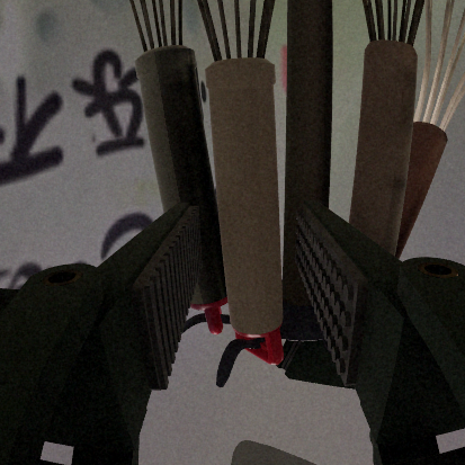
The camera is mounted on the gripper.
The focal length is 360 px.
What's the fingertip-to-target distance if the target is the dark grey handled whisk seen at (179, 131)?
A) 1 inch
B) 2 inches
B
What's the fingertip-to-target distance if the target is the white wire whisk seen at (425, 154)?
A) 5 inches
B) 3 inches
B
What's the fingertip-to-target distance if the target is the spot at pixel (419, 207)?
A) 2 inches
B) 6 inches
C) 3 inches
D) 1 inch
C
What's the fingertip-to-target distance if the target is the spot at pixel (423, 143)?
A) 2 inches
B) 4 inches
B
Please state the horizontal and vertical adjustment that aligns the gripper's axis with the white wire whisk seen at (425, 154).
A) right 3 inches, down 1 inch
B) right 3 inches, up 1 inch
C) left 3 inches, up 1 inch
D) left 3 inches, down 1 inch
B
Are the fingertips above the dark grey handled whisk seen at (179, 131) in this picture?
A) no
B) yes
A
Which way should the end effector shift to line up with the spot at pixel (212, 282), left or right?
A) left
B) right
A
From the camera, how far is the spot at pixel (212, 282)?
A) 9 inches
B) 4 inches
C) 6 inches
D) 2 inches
C
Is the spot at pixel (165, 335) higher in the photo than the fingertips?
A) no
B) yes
A
